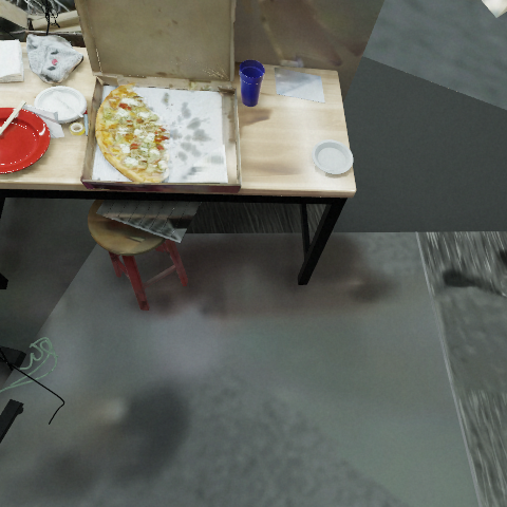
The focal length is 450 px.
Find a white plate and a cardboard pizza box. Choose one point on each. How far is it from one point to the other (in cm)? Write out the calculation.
White plate: at (332, 161), depth ≈ 162.2 cm
Cardboard pizza box: at (144, 29), depth ≈ 147.7 cm
Gap across the image ≈ 74.9 cm
Depth gap = 162.2 − 147.7 = 14.5 cm
Total distance = √(gap across the image² + depth gap²) = √(74.9² + 14.5²) = 76.3 cm
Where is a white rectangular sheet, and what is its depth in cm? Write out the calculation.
Pixel: (296, 85)
Opposite edges: (275, 80), (323, 89)
Apparent size = √((323 − 275)² + (89 − 80)²) = 49 px
Real size ≈ 18.8 cm
Depth = focal length × real size / apparent size = 450 × 18.8 / 49 = 172.7 cm
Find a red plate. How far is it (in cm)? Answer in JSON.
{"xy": [7, 148], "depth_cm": 139.6}
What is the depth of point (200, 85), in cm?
165.1
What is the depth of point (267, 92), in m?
1.71
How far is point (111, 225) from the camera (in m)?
1.69
